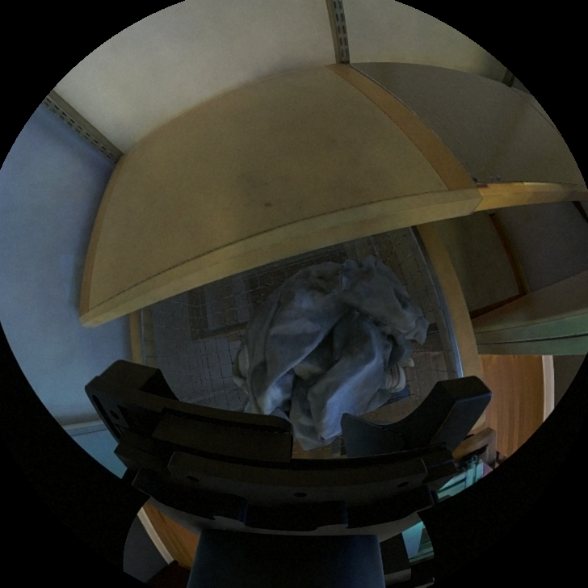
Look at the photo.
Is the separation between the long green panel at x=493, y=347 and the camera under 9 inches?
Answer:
No.
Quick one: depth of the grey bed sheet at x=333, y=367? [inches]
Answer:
10.9 inches.
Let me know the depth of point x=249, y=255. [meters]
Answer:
0.198 meters.
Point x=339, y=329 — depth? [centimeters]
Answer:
33.0 centimeters.
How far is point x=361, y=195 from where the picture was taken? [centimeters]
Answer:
18.4 centimeters.
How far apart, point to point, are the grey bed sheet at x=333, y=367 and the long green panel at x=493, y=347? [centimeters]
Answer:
53.7 centimeters.
